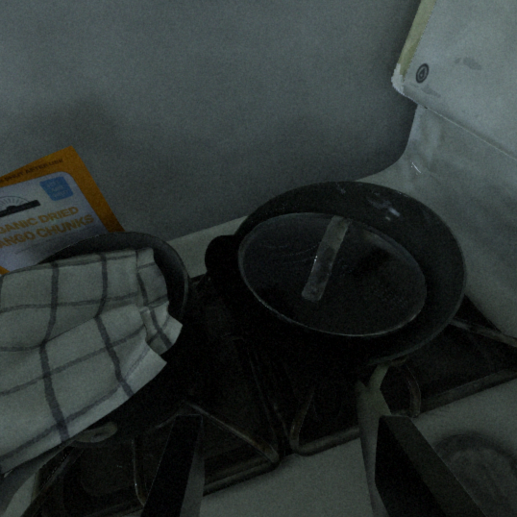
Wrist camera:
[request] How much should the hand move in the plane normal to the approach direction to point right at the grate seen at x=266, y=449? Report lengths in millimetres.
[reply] 3 millimetres to the right / 123 millimetres down.
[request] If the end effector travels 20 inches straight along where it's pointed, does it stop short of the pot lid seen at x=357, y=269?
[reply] Nope.
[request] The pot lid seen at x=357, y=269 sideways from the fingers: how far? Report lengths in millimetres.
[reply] 84 millimetres to the right.
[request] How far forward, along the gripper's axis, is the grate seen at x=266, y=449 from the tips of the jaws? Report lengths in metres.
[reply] Approx. 0.135 metres.
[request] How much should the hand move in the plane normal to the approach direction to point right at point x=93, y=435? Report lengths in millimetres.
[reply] 108 millimetres to the left / 83 millimetres down.
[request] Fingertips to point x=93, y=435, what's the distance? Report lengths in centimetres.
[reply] Approx. 17.0 centimetres.
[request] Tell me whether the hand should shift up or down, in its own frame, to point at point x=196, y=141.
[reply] Up.
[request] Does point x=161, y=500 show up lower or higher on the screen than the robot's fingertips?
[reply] Lower.
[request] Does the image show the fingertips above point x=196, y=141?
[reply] Nope.
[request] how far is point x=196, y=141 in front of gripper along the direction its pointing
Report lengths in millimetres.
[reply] Approx. 331 millimetres.
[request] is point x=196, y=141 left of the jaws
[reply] Yep.
